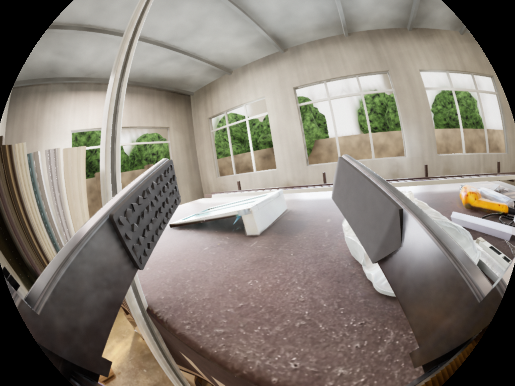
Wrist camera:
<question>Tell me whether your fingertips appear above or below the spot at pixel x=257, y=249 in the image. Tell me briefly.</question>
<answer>In the image, the fingertips are above the spot at pixel x=257, y=249.</answer>
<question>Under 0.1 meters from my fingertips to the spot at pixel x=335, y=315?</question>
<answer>No.</answer>
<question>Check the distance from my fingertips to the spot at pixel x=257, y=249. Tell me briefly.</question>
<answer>The spot at pixel x=257, y=249 is 0.436 meters away.</answer>
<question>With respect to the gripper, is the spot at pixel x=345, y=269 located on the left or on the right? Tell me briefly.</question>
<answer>The spot at pixel x=345, y=269? right.</answer>
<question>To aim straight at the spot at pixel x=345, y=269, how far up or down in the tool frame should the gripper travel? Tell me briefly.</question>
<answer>0.253 meters down in the tool frame.</answer>
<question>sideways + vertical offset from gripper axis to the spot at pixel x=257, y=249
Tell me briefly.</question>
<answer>The gripper should go 0.007 meters right and 0.338 meters down.</answer>
